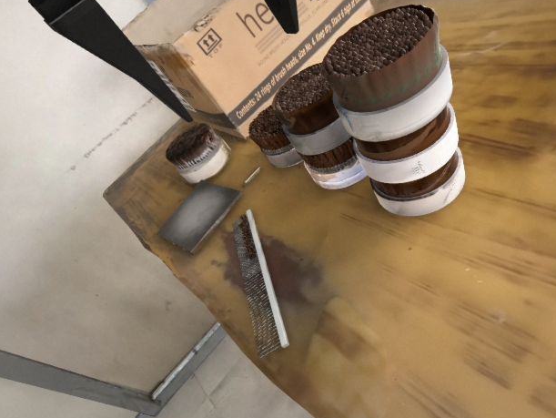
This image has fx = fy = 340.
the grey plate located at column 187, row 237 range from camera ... 17.8 inches
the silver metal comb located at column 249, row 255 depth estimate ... 14.5 inches
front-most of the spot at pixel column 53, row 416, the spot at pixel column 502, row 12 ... the spot at pixel column 502, row 12
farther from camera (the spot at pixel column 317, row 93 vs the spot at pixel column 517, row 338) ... the spot at pixel column 317, row 93
